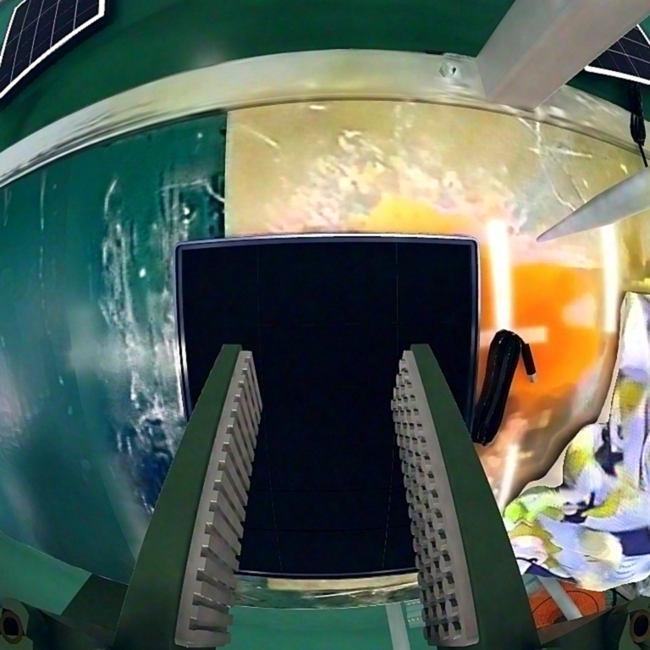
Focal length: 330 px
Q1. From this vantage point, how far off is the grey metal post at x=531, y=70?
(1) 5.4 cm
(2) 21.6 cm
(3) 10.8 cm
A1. (3)

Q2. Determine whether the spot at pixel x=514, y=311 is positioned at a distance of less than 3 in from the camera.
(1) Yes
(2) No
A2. (2)

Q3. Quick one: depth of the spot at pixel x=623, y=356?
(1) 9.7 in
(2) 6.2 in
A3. (2)

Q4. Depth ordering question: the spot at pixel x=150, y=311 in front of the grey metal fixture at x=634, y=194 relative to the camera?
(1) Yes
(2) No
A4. (2)

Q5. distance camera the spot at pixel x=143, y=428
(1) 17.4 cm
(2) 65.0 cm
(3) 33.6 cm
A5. (1)

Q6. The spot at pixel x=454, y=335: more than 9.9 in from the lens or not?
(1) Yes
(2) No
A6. (2)

